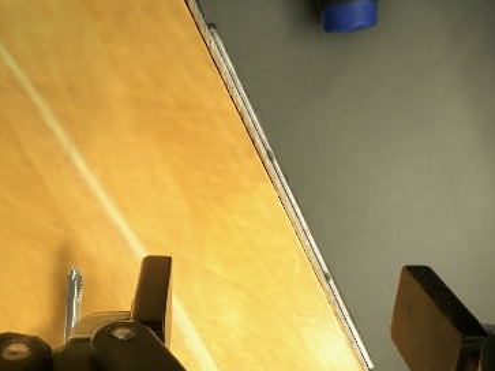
How far up or down in the gripper frame must the TCP shift to be aligned with the point at (188, 100)?
Answer:
1.6 inches up
Am I, at my fingertips, closer than 19 inches to the point at (340, 142)? Answer yes or no.
Answer:
yes
How far forward along the gripper's pointing direction does the point at (188, 100) sit relative to the gripper's fingertips?
Answer:
2.6 inches
